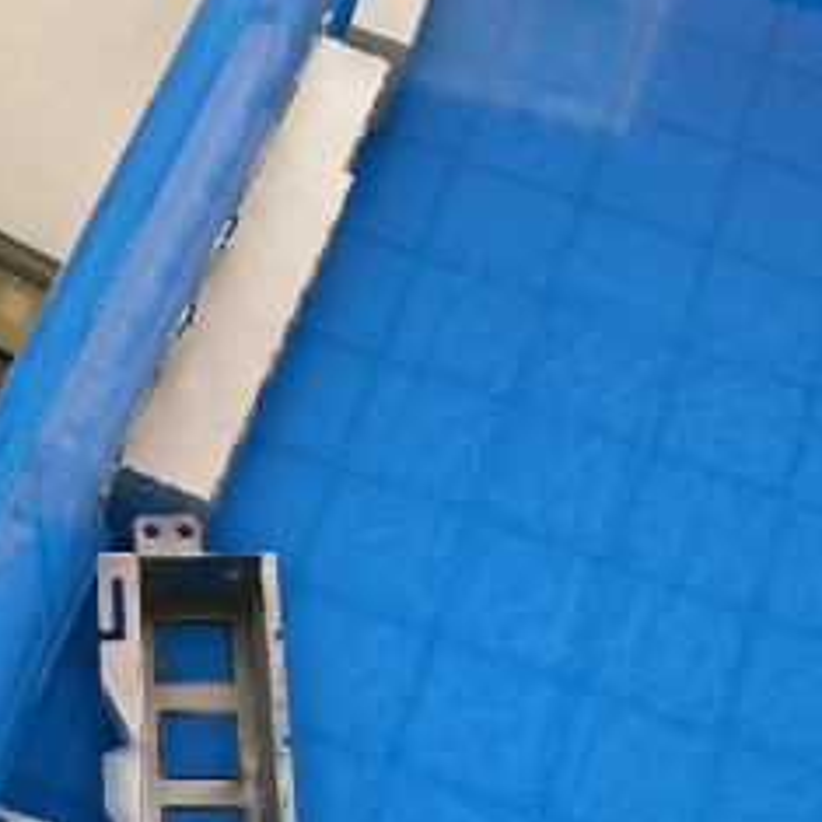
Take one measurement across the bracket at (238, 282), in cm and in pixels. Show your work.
Actual size: about 2.3 cm
Opposite edges: (203, 267), (300, 310)
Apparent size = sqrt((300 - 203)^2 + (310 - 267)^2) = 106 px
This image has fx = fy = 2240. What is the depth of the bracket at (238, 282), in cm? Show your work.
Distance from the camera = focal length * actual size / apparent size = 2240 * 2.3 / 106 = 48.6 cm
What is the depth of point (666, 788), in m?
0.450
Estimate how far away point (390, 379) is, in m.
0.490
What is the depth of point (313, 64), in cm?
49.5
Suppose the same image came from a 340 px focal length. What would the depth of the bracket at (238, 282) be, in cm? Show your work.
Distance from the camera = focal length * actual size / apparent size = 340 * 2.3 / 106 = 7.4 cm
